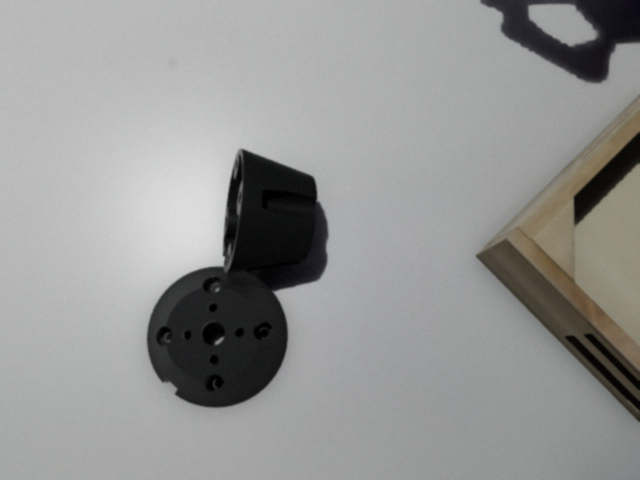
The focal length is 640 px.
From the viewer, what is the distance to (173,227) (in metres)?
0.348

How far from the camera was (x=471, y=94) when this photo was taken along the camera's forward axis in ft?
1.220

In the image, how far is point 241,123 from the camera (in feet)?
1.185

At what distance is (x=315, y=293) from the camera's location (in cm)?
34.5

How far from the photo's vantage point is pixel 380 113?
0.367 m

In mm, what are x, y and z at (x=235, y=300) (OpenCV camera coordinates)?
(-42, 30, 317)

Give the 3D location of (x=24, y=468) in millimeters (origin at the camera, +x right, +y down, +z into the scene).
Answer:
(-149, 115, 320)

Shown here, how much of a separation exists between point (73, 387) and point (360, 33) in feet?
0.832

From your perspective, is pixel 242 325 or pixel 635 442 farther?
pixel 635 442

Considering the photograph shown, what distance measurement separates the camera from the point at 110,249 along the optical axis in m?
0.344

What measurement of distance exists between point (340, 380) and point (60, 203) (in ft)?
0.589

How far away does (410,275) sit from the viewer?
1.147 ft

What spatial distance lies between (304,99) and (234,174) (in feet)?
0.228

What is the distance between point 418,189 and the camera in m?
0.359

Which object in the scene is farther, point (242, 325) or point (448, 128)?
point (448, 128)

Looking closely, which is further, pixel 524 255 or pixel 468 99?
pixel 468 99

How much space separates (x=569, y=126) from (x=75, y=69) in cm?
28.6
